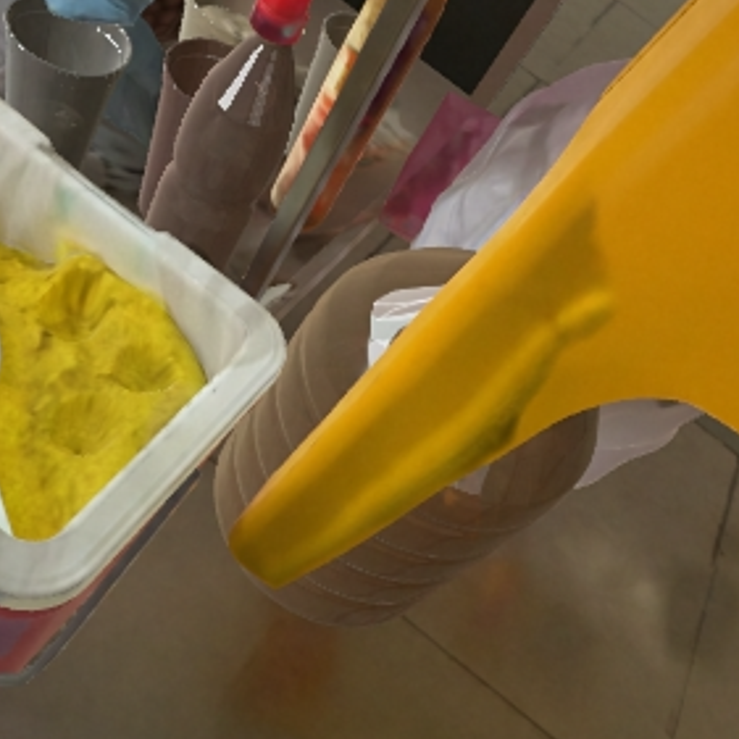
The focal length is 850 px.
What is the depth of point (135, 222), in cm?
55.6
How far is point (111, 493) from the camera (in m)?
0.434
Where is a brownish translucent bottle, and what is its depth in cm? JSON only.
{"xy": [214, 177], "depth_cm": 59.7}
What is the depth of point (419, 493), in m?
0.390
